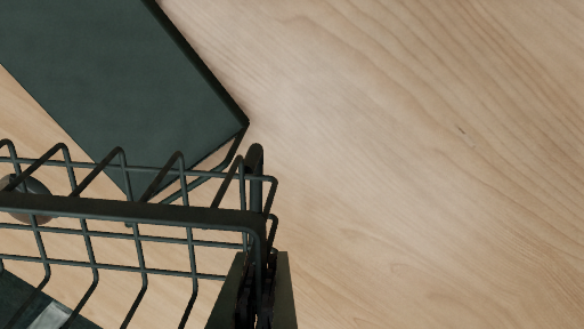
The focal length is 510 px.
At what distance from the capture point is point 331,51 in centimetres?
32.1

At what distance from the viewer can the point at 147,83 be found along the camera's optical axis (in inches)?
12.81

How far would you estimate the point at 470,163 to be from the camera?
34.6 cm

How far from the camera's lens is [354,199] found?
0.371m

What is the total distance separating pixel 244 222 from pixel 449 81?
20.6cm

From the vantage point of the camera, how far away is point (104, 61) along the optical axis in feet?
1.044

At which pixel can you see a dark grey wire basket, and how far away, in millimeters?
[127,210], 172 millimeters

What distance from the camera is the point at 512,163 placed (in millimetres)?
342

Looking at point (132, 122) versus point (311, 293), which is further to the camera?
point (311, 293)

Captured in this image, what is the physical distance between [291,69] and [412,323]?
0.237 m

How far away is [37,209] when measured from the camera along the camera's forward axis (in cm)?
17.3

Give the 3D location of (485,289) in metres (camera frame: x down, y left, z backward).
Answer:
(0.097, -0.150, -0.395)

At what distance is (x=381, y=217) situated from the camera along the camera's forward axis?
37.5 cm

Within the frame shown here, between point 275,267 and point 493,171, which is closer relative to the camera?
point 275,267

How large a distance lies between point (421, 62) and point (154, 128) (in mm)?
177

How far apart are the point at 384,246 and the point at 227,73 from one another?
174mm

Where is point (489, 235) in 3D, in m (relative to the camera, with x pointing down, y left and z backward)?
(0.052, -0.145, -0.371)

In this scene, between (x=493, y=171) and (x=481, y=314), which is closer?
(x=493, y=171)
